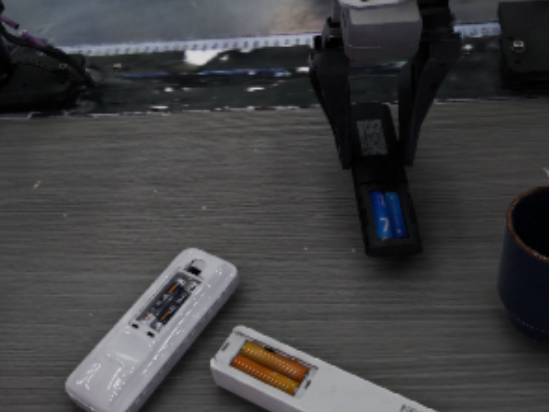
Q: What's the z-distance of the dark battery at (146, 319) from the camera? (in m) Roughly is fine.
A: 0.45 m
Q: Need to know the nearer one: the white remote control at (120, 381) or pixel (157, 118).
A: the white remote control at (120, 381)
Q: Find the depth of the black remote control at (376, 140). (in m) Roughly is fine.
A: 0.54 m
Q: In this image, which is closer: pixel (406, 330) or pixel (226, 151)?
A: pixel (406, 330)
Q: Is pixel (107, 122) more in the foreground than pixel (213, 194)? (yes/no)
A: no
